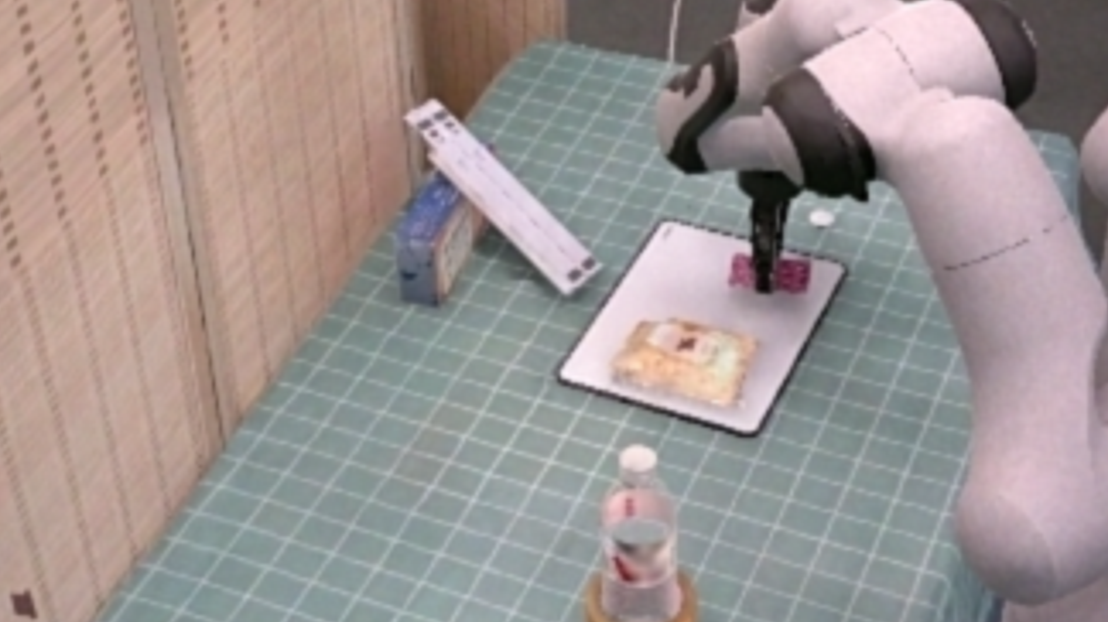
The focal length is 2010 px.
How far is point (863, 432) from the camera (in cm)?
201.1
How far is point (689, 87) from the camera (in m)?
1.836
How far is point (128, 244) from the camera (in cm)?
178.1
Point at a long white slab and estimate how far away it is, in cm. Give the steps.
Pixel: (459, 165)
Edge pixels: (414, 109), (584, 279)
Size in pixels = sqrt((584 - 414)^2 + (279 - 109)^2) = 240 px
Actual size ≈ 26.7 cm
Distance from the camera = focal length * actual size / size in pixels = 2010 * 26.7 / 240 = 223.6 cm
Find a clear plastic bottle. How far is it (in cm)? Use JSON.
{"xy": [648, 548], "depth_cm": 168.8}
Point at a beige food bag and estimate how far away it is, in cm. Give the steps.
Pixel: (706, 367)
Edge pixels: (625, 341), (745, 372)
Size in pixels = sqrt((745 - 625)^2 + (372 - 341)^2) = 124 px
Actual size ≈ 12.7 cm
Distance from the camera = focal length * actual size / size in pixels = 2010 * 12.7 / 124 = 205.9 cm
